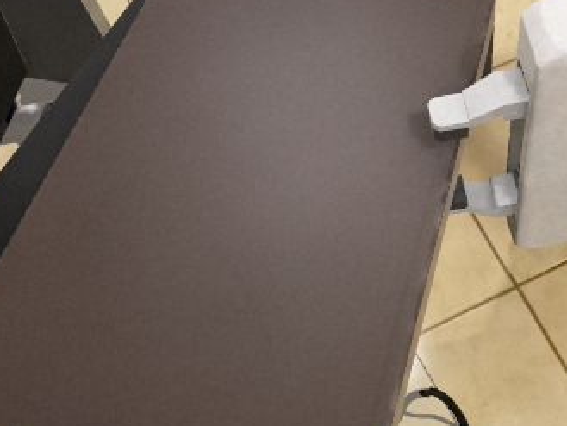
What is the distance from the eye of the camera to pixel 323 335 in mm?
373

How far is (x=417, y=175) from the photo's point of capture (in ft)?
1.32

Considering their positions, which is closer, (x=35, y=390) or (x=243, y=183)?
(x=35, y=390)

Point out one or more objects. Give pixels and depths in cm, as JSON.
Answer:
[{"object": "bound folder", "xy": [197, 300], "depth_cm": 39.4}]

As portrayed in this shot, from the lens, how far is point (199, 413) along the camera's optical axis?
1.207 feet

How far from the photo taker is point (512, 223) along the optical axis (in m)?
0.47

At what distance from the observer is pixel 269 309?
0.38 m

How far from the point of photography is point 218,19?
0.48 m

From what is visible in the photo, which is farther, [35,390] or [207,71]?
[207,71]

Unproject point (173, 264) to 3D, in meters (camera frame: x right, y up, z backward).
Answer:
(-0.053, -0.025, -0.406)

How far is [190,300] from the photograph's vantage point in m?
0.40

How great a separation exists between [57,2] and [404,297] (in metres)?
0.79

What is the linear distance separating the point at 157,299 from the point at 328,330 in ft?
0.28

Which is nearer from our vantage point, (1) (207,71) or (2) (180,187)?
(2) (180,187)

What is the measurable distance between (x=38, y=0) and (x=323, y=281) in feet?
2.50

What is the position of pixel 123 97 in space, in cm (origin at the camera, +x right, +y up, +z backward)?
(-9.0, 6.7, -46.5)

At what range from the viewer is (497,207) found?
0.45 m

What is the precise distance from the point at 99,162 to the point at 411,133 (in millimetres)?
170
